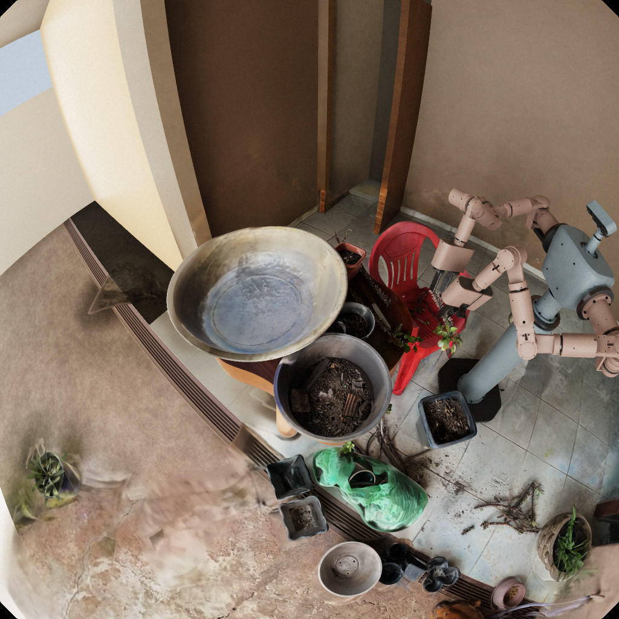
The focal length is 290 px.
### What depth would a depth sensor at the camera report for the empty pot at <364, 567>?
The camera is 1040 millimetres from the empty pot at <364, 567>.

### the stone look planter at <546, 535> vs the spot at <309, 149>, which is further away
The farther one is the spot at <309, 149>.

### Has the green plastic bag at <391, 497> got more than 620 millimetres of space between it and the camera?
yes

